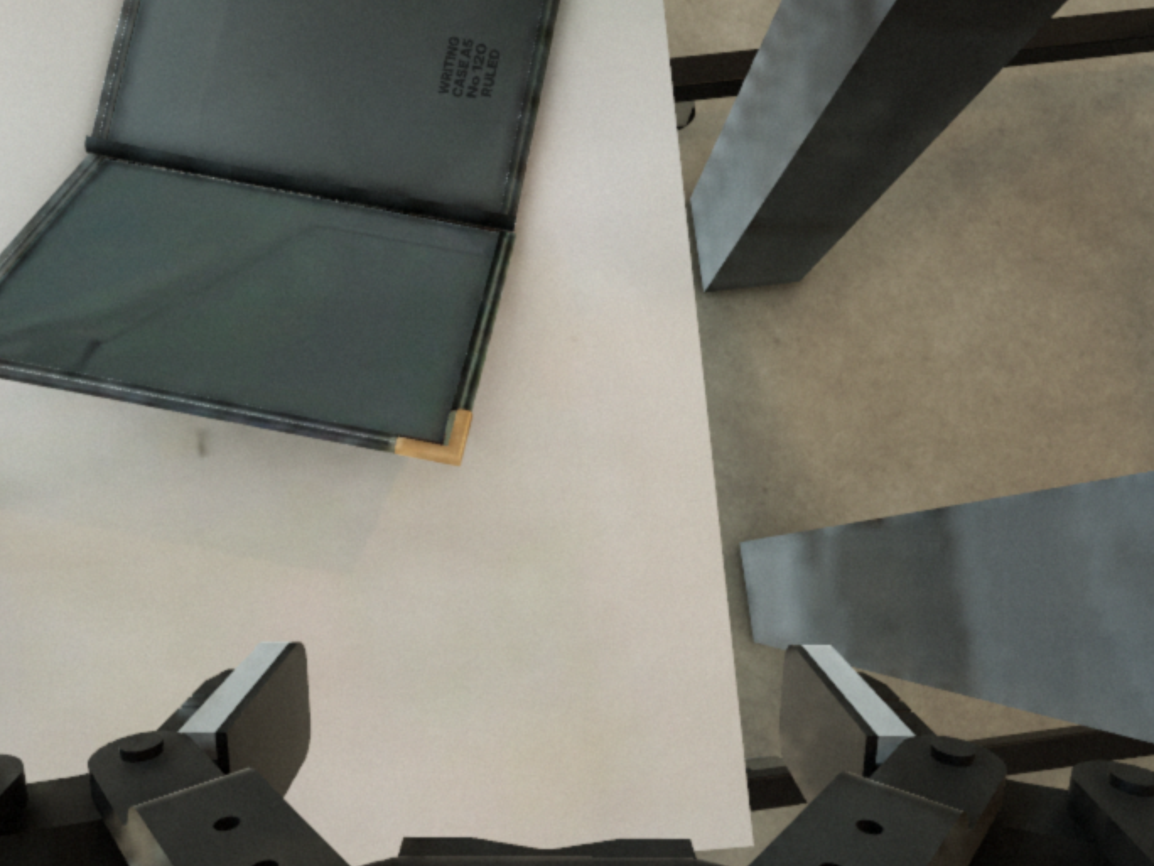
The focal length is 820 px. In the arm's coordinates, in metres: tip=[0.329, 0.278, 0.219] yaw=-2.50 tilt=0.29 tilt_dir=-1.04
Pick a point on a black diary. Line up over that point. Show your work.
Black diary: at (321, 44)
Going straight down, the gripper lands at: (525, 618)
Error right in the picture ≈ -0.104 m
Error up in the picture ≈ 0.290 m
Picture right, in the arm's axes = (cos(yaw), sin(yaw)) = (cos(-2.50), sin(-2.50)) = (-0.801, -0.598)
Picture up, in the arm's axes = (-sin(yaw), cos(yaw)) = (0.598, -0.801)
Move = error right · picture right + error up · picture up = -0.104 · (-0.801, -0.598) + 0.290 · (0.598, -0.801) = (0.257, -0.170) m
New position = tip + move = (0.329, 0.278) + (0.257, -0.170) = (0.586, 0.108) m
Distance to move = √(0.257² + (-0.170)²) = 0.308 m
Lined up to begin with (within 0.02 m)? 0.308 ≥ 0.02, so no
